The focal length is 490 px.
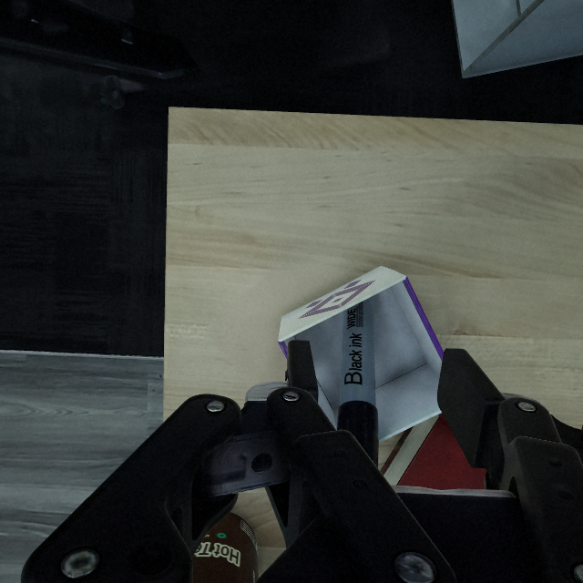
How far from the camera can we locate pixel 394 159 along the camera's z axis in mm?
345

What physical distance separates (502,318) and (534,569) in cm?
30.1

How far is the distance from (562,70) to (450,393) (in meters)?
1.303

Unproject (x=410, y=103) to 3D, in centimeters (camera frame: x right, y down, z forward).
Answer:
(28.6, -45.2, 118.4)

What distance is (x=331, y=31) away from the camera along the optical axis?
1.168 m

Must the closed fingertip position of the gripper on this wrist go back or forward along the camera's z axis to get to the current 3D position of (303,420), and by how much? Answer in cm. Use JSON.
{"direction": "back", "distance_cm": 5.9}

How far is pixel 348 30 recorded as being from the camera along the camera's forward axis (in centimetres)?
116.8

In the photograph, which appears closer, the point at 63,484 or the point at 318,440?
the point at 318,440

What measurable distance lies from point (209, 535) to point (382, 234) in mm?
238

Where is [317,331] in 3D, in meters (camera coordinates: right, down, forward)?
(0.019, 0.029, 0.355)

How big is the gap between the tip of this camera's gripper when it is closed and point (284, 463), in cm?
6.1

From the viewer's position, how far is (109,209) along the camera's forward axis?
1216 mm

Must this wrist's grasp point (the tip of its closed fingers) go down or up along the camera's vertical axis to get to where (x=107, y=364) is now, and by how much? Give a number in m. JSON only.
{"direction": "down", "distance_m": 0.161}

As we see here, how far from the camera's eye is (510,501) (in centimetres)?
9.4

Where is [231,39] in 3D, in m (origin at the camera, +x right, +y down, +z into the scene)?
(-0.142, -0.599, 1.172)

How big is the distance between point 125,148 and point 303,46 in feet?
1.619

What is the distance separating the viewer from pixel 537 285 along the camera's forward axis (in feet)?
1.160

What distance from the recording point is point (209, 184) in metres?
0.348

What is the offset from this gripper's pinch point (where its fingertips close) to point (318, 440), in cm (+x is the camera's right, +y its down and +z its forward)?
(-2.3, 0.3, -7.4)

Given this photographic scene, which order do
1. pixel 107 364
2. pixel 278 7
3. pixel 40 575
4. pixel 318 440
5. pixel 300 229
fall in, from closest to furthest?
pixel 40 575, pixel 318 440, pixel 300 229, pixel 278 7, pixel 107 364

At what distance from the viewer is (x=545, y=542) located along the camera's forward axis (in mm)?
76

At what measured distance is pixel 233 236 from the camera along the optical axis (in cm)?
35.1

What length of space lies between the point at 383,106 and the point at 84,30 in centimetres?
68.1

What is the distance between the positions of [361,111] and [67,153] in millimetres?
721

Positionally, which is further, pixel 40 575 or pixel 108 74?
pixel 108 74

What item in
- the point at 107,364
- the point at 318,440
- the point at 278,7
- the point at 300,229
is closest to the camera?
the point at 318,440

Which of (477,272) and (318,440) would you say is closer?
(318,440)
